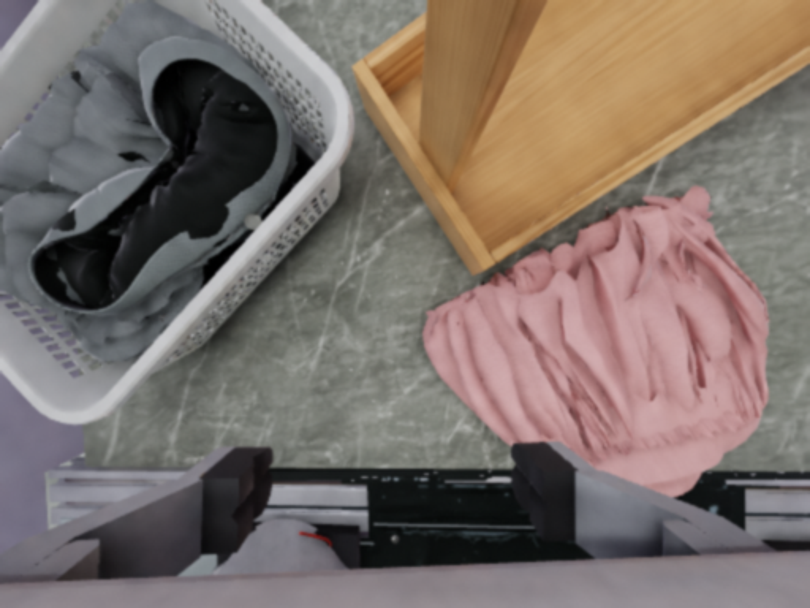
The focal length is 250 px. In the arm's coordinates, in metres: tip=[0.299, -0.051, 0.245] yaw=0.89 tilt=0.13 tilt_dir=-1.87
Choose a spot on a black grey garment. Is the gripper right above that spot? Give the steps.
Black grey garment: pixel (146, 236)
Going straight down, the gripper lands at: (414, 344)
Error right in the image ≈ -0.223 m
Error up in the image ≈ 0.102 m
Image right, in the arm's axes = (cos(yaw), sin(yaw)) = (cos(0.89), sin(0.89)) = (0.629, 0.777)
Image up, in the arm's axes = (-sin(yaw), cos(yaw)) = (-0.777, 0.629)
Move = error right · image right + error up · image up = -0.223 · (0.629, 0.777) + 0.102 · (-0.777, 0.629) = (-0.220, -0.109) m
Goal = tip + move = (0.299, -0.051) + (-0.220, -0.109) = (0.079, -0.160) m
Length of the move = √((-0.220)² + (-0.109)²) = 0.246 m
Lined up (within 0.02 m)? 0.246 ≥ 0.02, so no
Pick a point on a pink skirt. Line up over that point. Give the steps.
Pink skirt: pixel (622, 357)
Going straight down, the gripper lands at: (414, 344)
Error right in the image ≈ 0.211 m
Error up in the image ≈ -0.002 m
Image right, in the arm's axes = (cos(yaw), sin(yaw)) = (cos(0.89), sin(0.89)) = (0.629, 0.777)
Image up, in the arm's axes = (-sin(yaw), cos(yaw)) = (-0.777, 0.629)
Move = error right · image right + error up · image up = 0.211 · (0.629, 0.777) + (-0.002) · (-0.777, 0.629) = (0.134, 0.163) m
Goal = tip + move = (0.299, -0.051) + (0.134, 0.163) = (0.433, 0.112) m
Length of the move = √(0.134² + 0.163²) = 0.211 m
Lined up before the move (within 0.02 m)? 0.211 ≥ 0.02, so no
